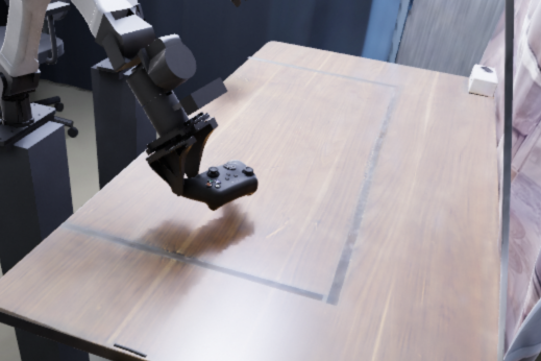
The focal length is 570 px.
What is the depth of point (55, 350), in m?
1.587
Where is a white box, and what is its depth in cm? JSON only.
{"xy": [489, 80], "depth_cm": 163.0}
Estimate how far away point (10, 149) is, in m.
1.213
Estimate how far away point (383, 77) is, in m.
1.722
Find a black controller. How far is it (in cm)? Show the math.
Position in the image: (227, 179)
Endpoints: (188, 198), (253, 171)
Size in the image = √((253 - 188)² + (198 - 171)²) = 70 px
Real size ≈ 12.6 cm
Depth = focal length × real size / size in the image = 570 × 12.6 / 70 = 102.6 cm
